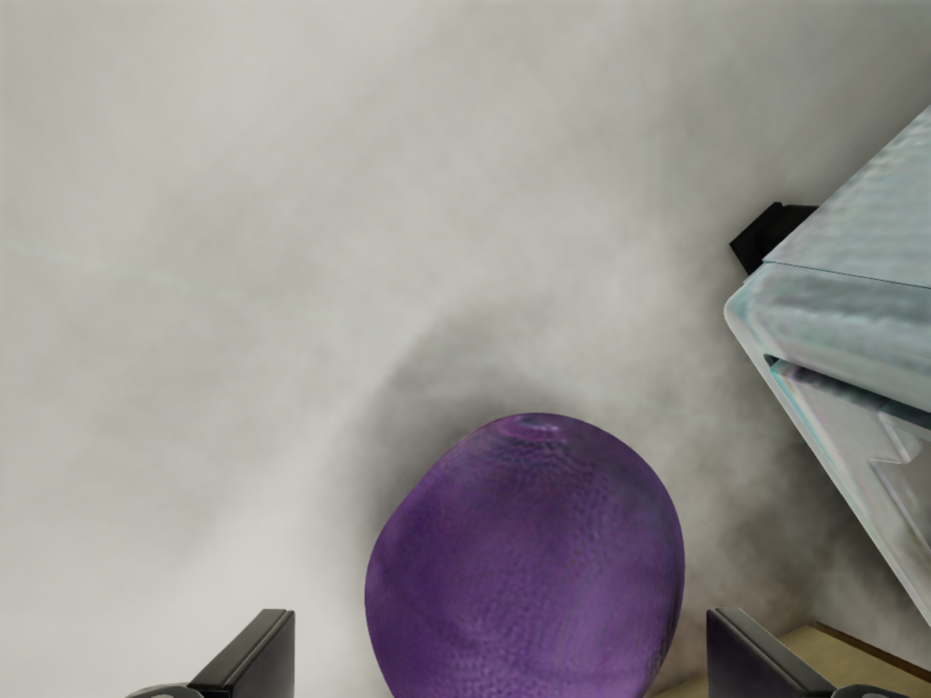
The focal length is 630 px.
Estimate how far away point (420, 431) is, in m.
0.173
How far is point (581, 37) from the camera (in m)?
0.157
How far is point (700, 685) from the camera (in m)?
0.219
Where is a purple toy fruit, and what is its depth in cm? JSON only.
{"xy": [496, 610], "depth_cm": 12.6}
